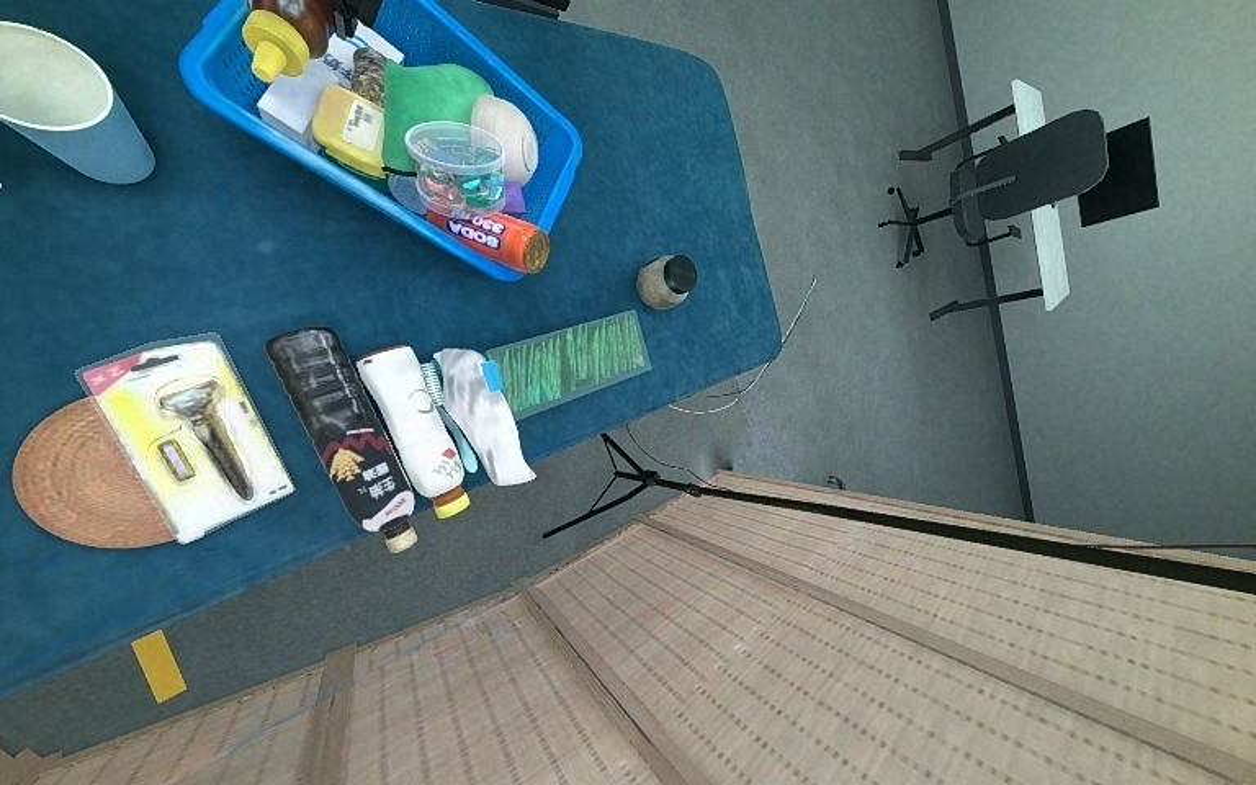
- Please report the distance between the lens and the razor. Roughly is fine.
- Approximately 16 inches
- Sanity check: how long is the white bottle at (422, 440) really? Roughly is fine.
- Approximately 8 inches
- How long is the razor from one end to the other? Roughly is fine.
- Approximately 8 inches
- Estimate the distance that separates the razor at (197, 419) and the clear container at (457, 201). Roughly is fine.
- Approximately 14 inches
